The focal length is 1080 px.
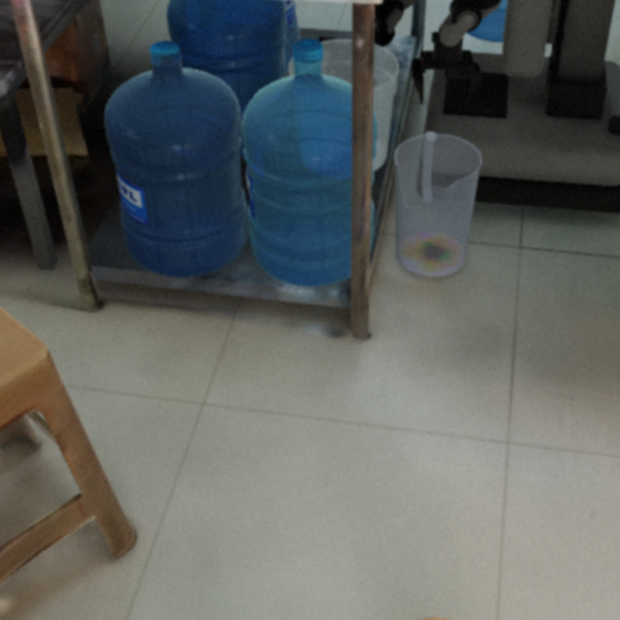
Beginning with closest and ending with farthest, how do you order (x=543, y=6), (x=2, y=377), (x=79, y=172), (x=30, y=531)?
(x=2, y=377)
(x=30, y=531)
(x=543, y=6)
(x=79, y=172)

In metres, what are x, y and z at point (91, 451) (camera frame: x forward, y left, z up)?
(1.727, 0.351, -0.227)

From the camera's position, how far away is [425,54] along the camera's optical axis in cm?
216.6

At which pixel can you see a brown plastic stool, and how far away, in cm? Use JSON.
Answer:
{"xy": [22, 381], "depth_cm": 155.3}

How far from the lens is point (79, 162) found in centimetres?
257.3

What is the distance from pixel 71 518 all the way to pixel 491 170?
126.0 centimetres

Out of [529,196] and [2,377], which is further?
[529,196]

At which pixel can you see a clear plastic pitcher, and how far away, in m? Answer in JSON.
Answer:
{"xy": [422, 160], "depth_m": 2.382}

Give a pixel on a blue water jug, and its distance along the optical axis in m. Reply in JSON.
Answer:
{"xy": [205, 220], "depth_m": 2.169}

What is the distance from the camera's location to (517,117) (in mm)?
2524

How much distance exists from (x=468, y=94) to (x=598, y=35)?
42.1cm

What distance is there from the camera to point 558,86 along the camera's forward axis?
2469 millimetres

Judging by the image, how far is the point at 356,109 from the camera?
1883mm

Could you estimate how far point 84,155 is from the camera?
8.405 ft

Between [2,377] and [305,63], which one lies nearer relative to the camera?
[2,377]

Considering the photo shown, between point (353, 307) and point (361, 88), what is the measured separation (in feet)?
1.68

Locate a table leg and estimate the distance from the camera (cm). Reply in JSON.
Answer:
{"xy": [360, 210], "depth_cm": 202.7}

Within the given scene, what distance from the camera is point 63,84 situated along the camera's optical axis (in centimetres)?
280.1

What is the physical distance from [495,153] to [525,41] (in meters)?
0.26

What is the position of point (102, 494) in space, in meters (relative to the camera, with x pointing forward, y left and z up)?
(1.774, 0.342, -0.304)

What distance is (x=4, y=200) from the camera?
103.98 inches

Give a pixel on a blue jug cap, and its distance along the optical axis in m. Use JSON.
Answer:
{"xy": [308, 52], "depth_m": 1.969}
